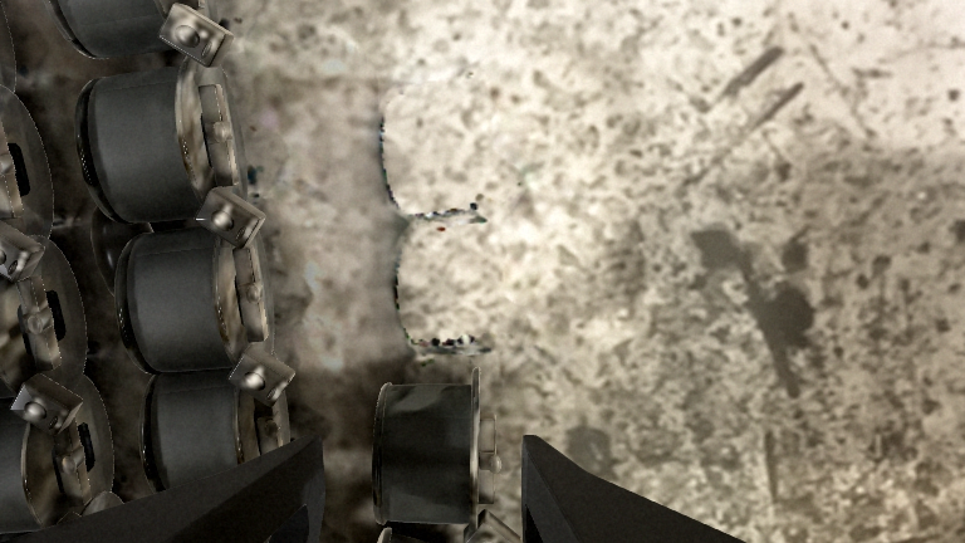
Q: how far should the hand go to the side and up or down to be in front of point (236, 147)
In cm, please. Format: JSON Count right and down as positive.
A: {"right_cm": -4.1, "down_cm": -5.3}
Q: Measure the sideways offset of point (481, 485) from the jaws. In cm, please. Format: JSON Positive means right.
A: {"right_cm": 1.1}
Q: Which side of the fingers is point (172, 18) on, and how far over? In cm, please. Format: JSON Positive means right.
A: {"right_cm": -4.3}
Q: For the hand to aim right at point (481, 485), up or down according to its camera? Format: JSON
A: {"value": "down"}
Q: Approach-axis distance from fingertips to point (236, 147), please. In cm, please. Format: JSON
A: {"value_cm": 3.9}
Q: Ignoring left-right and up-down, how far ahead of the fingers along the tool axis is point (172, 18)? In cm, please. Format: JSON
A: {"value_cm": 1.8}
Q: Up or down in my own frame, to aim at point (172, 18)? Format: JSON
A: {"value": "up"}
Q: How far does the hand need to go straight ahead to be even with point (481, 485)? In cm, please. Format: JSON
A: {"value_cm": 1.4}
